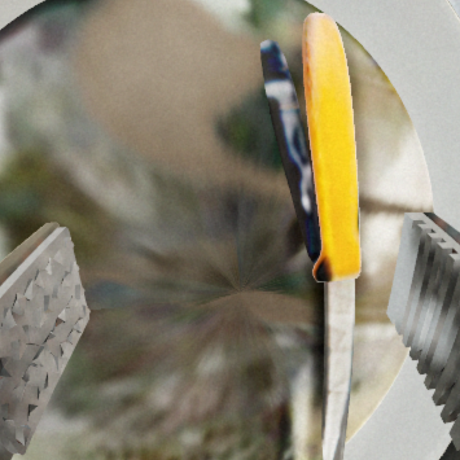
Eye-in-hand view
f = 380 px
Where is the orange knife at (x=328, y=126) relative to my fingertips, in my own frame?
31 mm right, then 21 mm up, then 63 mm forward.
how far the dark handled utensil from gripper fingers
Approximately 69 mm.
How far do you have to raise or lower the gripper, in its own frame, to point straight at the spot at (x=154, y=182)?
7 mm up.
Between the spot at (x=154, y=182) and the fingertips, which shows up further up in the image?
The spot at (x=154, y=182).
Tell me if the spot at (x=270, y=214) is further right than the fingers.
Yes.
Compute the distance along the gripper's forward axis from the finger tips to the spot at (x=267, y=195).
Approximately 54 mm.
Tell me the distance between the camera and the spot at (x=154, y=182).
Approximately 106 mm.
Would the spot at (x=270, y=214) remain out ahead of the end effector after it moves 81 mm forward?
No.
